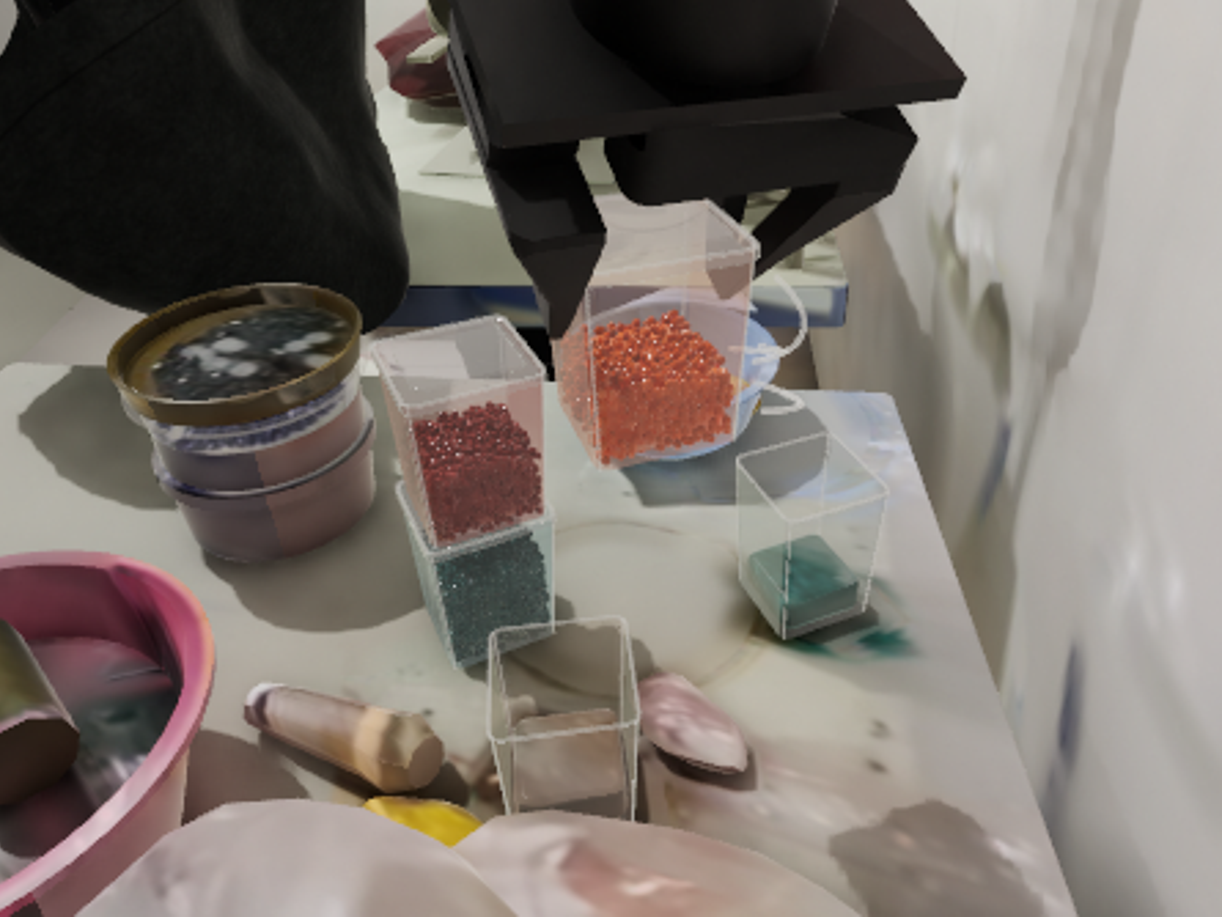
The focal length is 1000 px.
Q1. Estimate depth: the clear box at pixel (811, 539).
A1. 39.2 cm

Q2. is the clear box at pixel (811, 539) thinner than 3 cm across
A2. nope

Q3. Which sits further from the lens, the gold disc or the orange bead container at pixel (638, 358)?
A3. the gold disc

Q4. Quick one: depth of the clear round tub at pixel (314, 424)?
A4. 43.6 cm

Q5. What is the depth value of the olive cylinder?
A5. 30.0 cm

